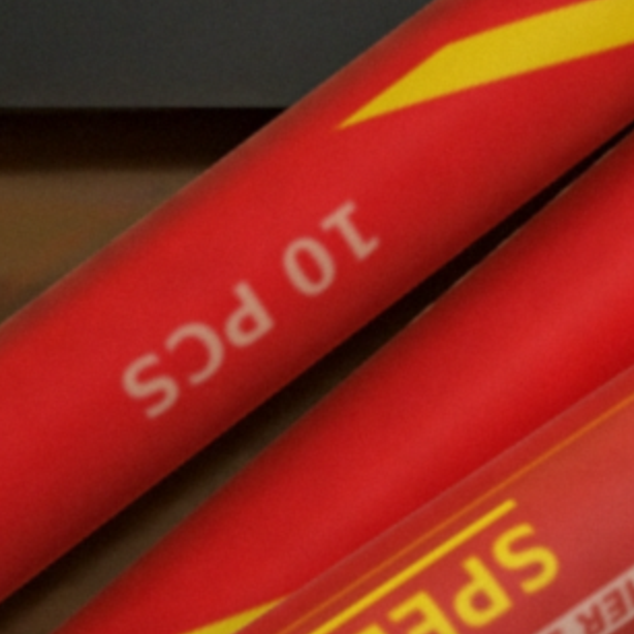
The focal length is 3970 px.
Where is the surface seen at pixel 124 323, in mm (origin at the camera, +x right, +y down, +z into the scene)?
(-58, 2, 1206)

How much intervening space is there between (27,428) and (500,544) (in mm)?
150

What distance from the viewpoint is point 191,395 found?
121.0 centimetres

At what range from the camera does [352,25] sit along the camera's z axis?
129.4 centimetres

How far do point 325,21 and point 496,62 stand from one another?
91 mm

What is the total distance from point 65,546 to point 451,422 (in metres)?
0.12

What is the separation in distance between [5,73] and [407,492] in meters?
0.20

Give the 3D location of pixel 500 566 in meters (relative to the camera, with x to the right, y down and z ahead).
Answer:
(0.053, 0.073, 1.155)

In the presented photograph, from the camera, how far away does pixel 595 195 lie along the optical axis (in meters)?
1.25

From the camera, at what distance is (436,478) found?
1.21 metres

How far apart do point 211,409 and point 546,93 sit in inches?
5.58

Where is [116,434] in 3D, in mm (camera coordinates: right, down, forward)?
(-61, 36, 1205)

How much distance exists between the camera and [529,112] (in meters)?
1.22

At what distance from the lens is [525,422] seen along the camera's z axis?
122.2 cm

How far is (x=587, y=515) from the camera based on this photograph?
1.17 metres

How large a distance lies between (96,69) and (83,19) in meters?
0.02

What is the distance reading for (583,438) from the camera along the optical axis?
118.5cm

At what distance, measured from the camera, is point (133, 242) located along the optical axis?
1.22m
